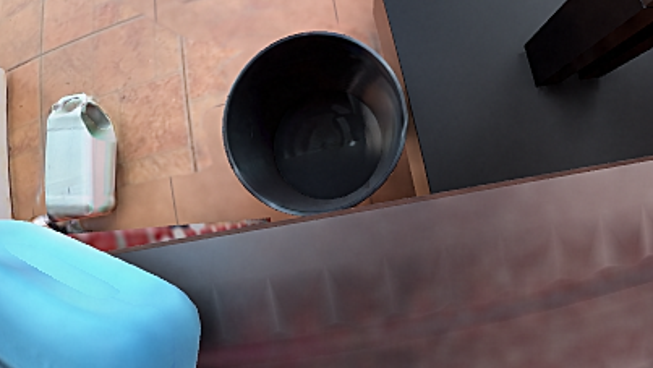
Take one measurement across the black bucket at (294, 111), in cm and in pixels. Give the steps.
Physical size: about 31.5 cm
Edge pixels: (222, 138), (406, 106)
Size in pixels = sqrt((406 - 222)^2 + (138 - 106)^2) = 187 px
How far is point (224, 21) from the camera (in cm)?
97.5
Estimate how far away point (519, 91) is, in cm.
73.8
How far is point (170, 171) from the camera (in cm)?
97.3
